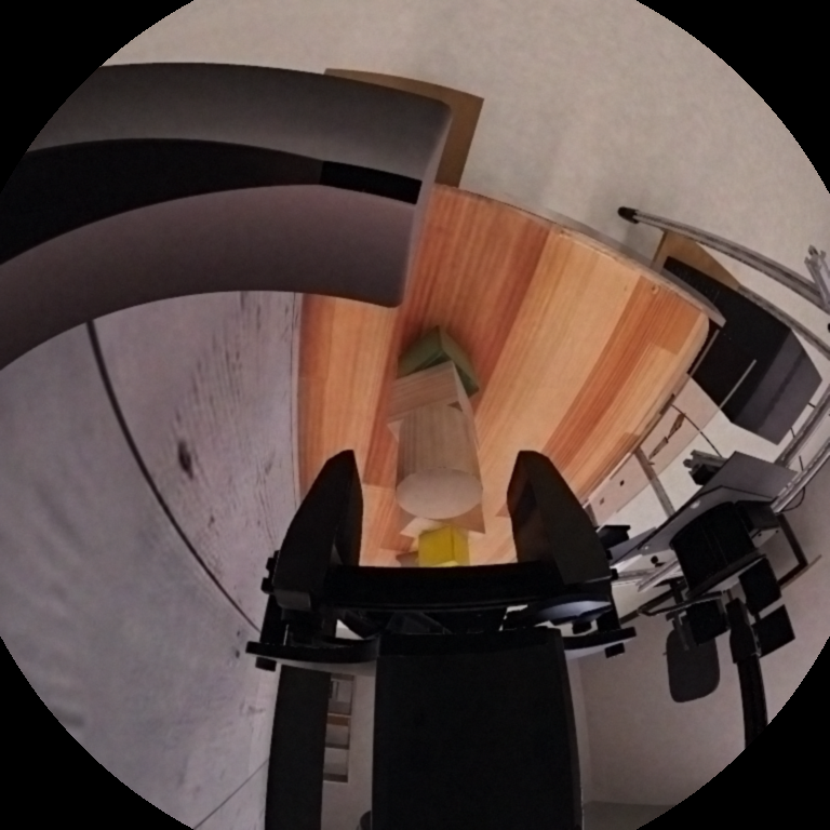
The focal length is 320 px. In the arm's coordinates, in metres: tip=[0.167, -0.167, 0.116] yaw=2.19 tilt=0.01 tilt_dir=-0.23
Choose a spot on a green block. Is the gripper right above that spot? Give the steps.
Green block: pixel (436, 347)
Where the gripper would land: (435, 431)
Error right in the image ≈ 0.001 m
Error up in the image ≈ 0.019 m
Image right, in the arm's axes = (cos(yaw), sin(yaw)) = (cos(2.19), sin(2.19)) = (-0.580, 0.814)
Image up, in the arm's axes = (-sin(yaw), cos(yaw)) = (-0.814, -0.580)
Move = error right × image right + error up × image up = 0.001 × (-0.580, 0.814) + 0.019 × (-0.814, -0.580) = (-0.016, -0.010) m
Target = tip + move = (0.167, -0.167) + (-0.016, -0.010) = (0.151, -0.177) m
Distance to move = √((-0.016)² + (-0.010)²) = 0.019 m
Lined up (within 0.02 m)? 0.019 < 0.02, so yes
